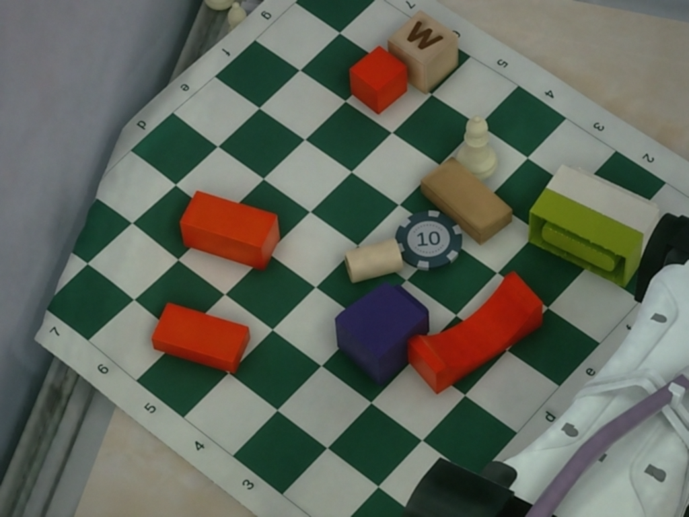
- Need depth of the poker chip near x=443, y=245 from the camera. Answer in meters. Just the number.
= 1.36
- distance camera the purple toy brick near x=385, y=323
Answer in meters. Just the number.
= 1.30
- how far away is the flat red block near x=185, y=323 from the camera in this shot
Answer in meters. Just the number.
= 1.32
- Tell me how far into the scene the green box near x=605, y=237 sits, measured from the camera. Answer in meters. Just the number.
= 1.32
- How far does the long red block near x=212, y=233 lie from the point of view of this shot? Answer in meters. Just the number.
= 1.34
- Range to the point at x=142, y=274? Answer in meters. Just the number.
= 1.36
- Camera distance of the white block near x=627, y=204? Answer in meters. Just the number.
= 1.33
